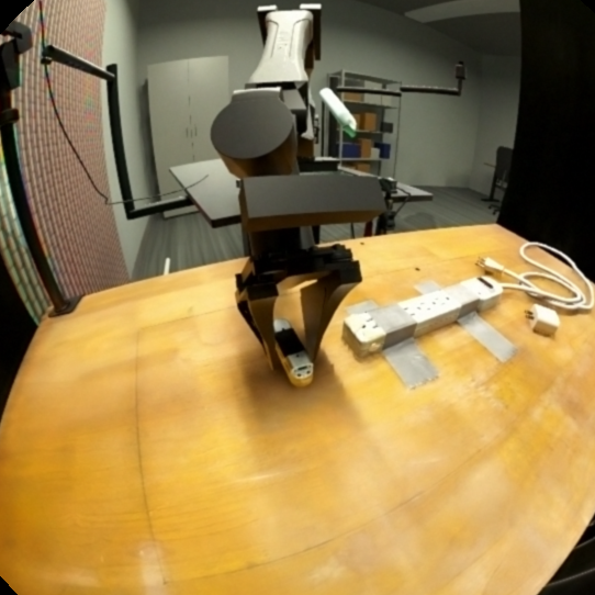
Operator: Tell me which of the white power strip seen at [441, 311] and point [193, 509] sits nearer to the lens.
Robot: Of the white power strip seen at [441, 311] and point [193, 509], the shallower in depth is point [193, 509].
Operator: Tell me which of the white charging adapter seen at [541, 322] and point [519, 138] sits nearer to the lens.
Robot: Of the white charging adapter seen at [541, 322] and point [519, 138], the shallower in depth is the white charging adapter seen at [541, 322].
Operator: Tell me which of the duct tape seen at [401, 336] and point [457, 234] sits nearer to the lens.
Robot: Of the duct tape seen at [401, 336] and point [457, 234], the shallower in depth is the duct tape seen at [401, 336].
Operator: Tell me which of point [382, 368] and point [91, 269] sits nearer to the lens.
Robot: Of point [382, 368] and point [91, 269], the shallower in depth is point [382, 368].
Operator: Tell me which of point [9, 338] and point [89, 200] sits nearer to the lens.
Robot: Of point [9, 338] and point [89, 200], the shallower in depth is point [9, 338].
Operator: What distance is there between the white charging adapter seen at [541, 322] and the white power strip seen at [441, 311]?
Robot: Measured in 3D, the distance from the white charging adapter seen at [541, 322] to the white power strip seen at [441, 311] is 18.1 cm.
